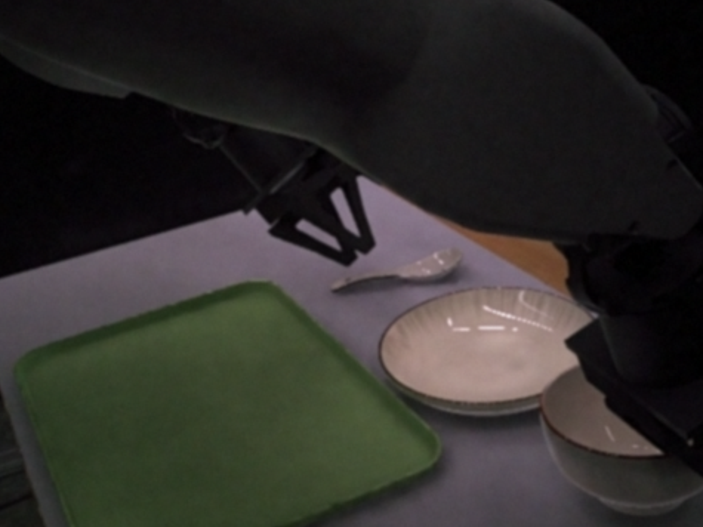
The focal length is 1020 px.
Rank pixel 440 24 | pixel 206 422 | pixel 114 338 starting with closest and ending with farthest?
1. pixel 440 24
2. pixel 206 422
3. pixel 114 338

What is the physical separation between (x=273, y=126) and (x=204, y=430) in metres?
0.49

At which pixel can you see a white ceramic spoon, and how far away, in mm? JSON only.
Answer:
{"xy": [443, 258], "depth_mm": 1032}

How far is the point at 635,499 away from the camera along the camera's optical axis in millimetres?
611

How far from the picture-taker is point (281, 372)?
0.89m

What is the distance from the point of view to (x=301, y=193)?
0.85 m

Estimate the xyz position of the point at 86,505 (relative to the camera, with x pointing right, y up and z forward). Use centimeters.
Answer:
(-19.4, -17.7, 74.3)

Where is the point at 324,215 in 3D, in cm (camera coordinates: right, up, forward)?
(-2.3, 4.1, 86.4)

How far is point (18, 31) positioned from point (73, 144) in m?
1.80

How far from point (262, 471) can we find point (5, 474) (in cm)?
126.7

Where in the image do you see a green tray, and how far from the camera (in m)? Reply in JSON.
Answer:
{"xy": [128, 398], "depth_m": 0.875}

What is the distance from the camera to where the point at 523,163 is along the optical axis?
401 mm

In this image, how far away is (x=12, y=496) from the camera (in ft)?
5.96

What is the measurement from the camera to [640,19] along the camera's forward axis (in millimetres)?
2248

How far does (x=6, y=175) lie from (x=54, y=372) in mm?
1151

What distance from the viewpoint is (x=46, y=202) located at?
6.667ft

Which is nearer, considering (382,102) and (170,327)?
(382,102)

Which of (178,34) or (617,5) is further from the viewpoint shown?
(617,5)

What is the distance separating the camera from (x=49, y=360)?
0.96m
